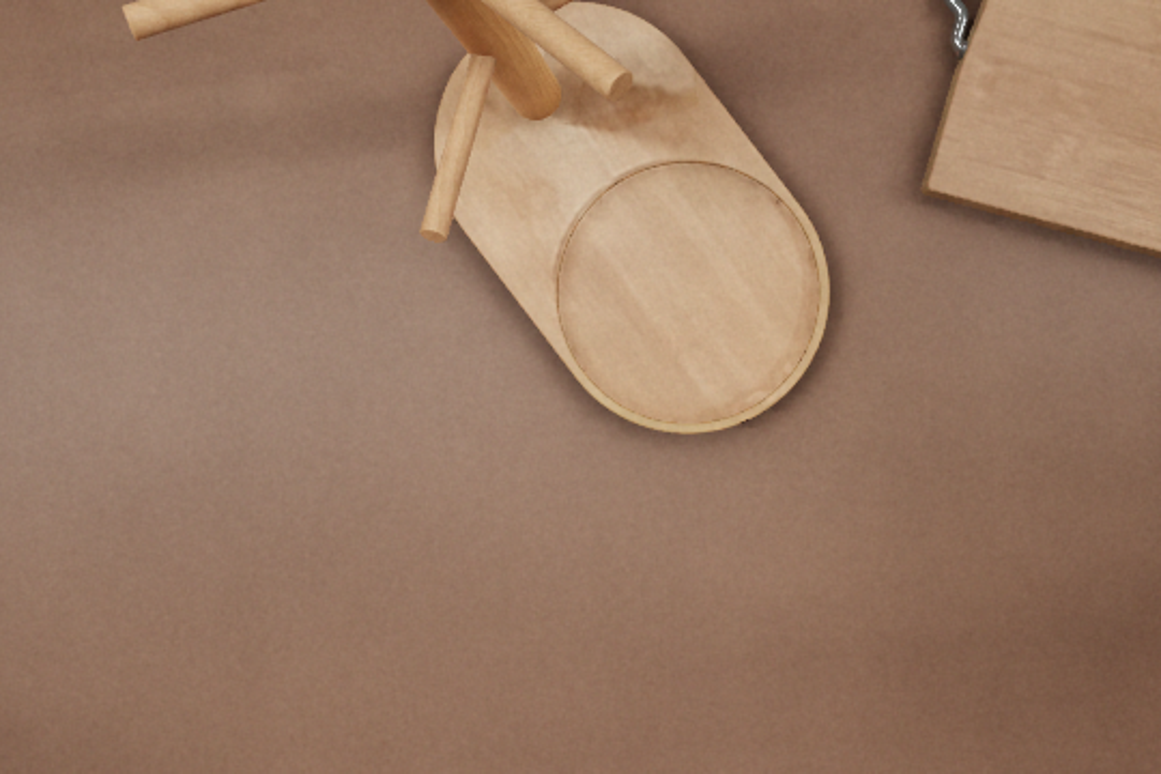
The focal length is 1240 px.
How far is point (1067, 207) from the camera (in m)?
0.554
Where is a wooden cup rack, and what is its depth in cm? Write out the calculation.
Position in the image: (581, 228)
Edges: (513, 295), (709, 87)
Apparent size = √((709 - 513)² + (295 - 87)²) = 286 px
Real size ≈ 13.0 cm
Depth = focal length · real size / apparent size = 1240 · 13.0 / 286 = 56.4 cm
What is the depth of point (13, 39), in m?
0.603
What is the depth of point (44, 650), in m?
0.609
